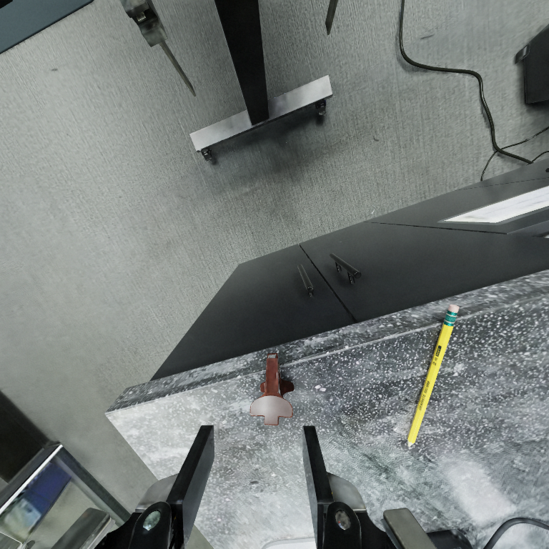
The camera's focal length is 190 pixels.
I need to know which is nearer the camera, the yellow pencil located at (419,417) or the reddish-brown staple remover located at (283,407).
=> That's the reddish-brown staple remover.
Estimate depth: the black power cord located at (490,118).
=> It's 83.1 centimeters away.
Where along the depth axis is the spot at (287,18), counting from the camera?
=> Around 76.0 centimeters.
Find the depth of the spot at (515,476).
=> It's 25.0 centimeters away.
